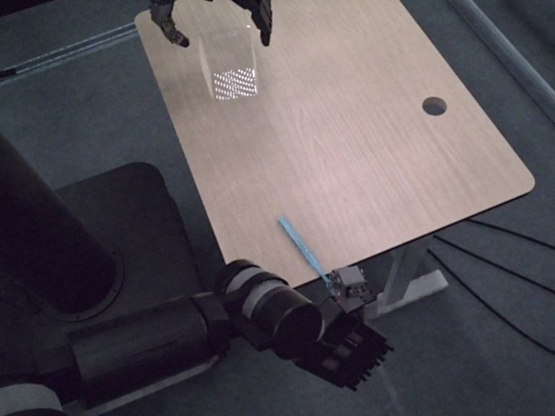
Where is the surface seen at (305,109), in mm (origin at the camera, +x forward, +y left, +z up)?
(1109, -59, 208)

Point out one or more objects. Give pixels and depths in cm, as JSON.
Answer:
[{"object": "light blue toothbrush", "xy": [306, 255], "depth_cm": 94.5}, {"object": "clear plastic cup", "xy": [232, 70], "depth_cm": 117.0}]

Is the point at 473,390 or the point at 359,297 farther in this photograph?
the point at 473,390

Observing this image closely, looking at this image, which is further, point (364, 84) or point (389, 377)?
point (389, 377)

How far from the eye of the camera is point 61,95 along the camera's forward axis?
78.85 inches

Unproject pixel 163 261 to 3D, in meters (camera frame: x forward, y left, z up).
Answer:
(1.207, 0.262, -0.124)

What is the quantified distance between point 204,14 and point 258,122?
1.166ft

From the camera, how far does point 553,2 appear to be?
204.9 centimetres

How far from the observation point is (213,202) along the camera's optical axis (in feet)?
3.341

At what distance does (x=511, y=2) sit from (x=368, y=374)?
1803mm

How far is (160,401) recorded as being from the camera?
1.450m

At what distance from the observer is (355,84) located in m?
1.130

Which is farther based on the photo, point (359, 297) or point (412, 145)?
point (412, 145)

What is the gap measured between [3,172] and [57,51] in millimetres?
1515

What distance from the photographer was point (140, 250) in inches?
48.22

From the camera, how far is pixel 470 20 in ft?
6.595

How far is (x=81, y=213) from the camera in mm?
1284

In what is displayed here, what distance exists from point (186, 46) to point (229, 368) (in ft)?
2.933
